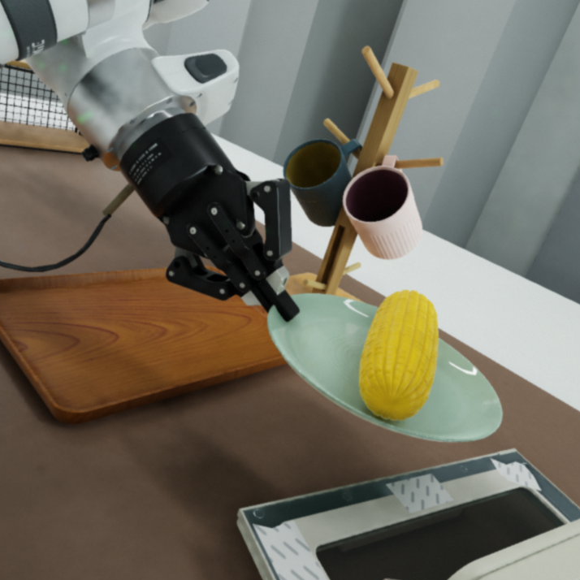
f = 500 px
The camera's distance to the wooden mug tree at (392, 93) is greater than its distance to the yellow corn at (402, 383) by 31.3 cm.
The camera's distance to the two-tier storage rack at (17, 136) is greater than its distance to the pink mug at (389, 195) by 35.8 cm.
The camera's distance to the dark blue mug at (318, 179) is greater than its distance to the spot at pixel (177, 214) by 32.8 cm.
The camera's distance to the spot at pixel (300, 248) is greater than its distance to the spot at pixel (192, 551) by 61.1 cm.
